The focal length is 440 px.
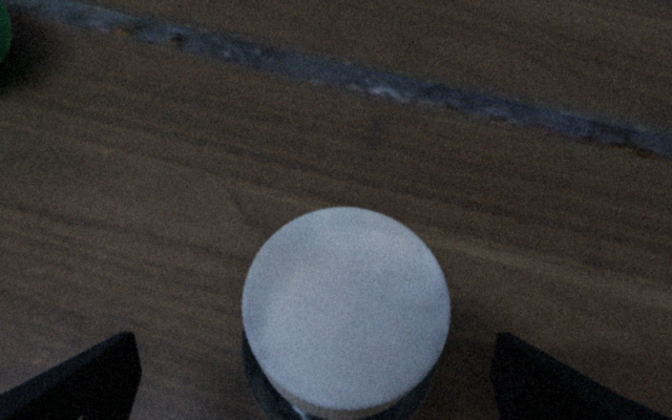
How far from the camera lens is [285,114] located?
0.205 metres

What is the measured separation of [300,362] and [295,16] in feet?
0.700

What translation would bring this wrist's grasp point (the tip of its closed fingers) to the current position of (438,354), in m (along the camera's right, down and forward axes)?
(0.022, -0.012, -0.038)

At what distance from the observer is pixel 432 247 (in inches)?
6.81

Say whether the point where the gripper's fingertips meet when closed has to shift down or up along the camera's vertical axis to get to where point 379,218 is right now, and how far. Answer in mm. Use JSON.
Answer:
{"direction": "up", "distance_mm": 34}

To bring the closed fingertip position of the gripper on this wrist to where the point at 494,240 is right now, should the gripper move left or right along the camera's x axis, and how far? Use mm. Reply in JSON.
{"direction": "right", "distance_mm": 67}

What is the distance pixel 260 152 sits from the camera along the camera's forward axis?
0.634ft

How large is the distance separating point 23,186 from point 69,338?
0.072m

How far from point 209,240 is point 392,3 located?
17.0 cm

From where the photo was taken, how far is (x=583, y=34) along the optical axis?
0.240 metres

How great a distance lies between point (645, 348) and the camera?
156 mm

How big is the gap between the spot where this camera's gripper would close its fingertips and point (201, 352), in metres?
0.059

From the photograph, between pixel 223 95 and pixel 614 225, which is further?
pixel 223 95

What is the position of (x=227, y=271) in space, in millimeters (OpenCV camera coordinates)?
(-41, 23, 165)

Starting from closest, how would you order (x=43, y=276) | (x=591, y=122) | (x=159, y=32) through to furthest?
(x=43, y=276) → (x=591, y=122) → (x=159, y=32)

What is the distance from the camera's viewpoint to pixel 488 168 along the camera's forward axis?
0.193 m

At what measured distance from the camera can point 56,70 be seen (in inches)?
8.42

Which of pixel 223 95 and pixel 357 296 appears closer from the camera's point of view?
pixel 357 296

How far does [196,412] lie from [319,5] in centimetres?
20.9

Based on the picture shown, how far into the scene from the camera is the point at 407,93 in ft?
0.701

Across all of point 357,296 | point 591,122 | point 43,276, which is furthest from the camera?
point 591,122

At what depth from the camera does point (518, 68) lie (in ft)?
0.738

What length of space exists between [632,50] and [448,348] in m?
0.196

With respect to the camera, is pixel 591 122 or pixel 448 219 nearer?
pixel 448 219

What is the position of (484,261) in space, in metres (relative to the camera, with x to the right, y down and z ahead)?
(0.058, 0.020, 0.171)

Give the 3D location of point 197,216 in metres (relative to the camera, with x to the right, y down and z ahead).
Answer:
(-0.055, 0.003, 0.177)

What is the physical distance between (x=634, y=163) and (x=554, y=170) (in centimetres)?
3.8
